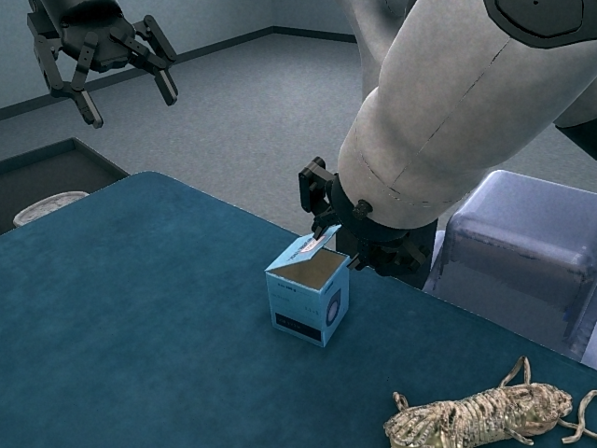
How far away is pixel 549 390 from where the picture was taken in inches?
15.59

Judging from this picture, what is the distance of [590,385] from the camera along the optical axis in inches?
17.61

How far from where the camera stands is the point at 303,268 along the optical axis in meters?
0.554

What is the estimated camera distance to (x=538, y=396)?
38.9 cm

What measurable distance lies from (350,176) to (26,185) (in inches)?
40.40

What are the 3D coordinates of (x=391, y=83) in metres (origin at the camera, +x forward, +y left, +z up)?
(0.217, -0.046, 0.069)

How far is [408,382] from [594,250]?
323 millimetres

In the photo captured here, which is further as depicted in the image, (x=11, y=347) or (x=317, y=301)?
(x=11, y=347)

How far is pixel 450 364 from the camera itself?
47.7cm

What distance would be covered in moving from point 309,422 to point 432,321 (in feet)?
0.634

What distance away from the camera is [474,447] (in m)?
0.403

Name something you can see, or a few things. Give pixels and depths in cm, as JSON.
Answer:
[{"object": "blue box", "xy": [320, 274], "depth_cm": 54.4}]

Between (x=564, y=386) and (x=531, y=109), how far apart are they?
1.257 ft

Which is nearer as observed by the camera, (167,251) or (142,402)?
(142,402)

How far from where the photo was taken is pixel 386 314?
542mm

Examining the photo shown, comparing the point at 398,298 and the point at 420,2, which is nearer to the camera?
the point at 420,2

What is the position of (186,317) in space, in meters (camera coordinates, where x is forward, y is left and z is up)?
(0.556, 0.140, -0.117)

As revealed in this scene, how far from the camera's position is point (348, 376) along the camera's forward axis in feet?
1.549
